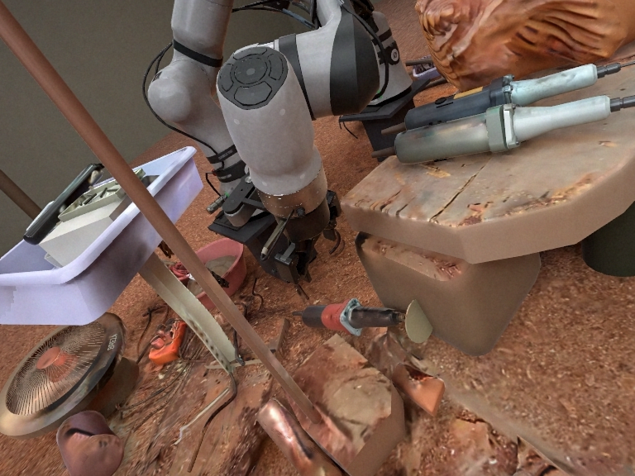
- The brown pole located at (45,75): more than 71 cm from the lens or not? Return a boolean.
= False
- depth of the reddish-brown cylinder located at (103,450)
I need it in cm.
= 80.8
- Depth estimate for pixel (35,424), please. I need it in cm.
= 88.4
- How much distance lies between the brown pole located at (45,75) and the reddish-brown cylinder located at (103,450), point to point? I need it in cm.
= 79.4
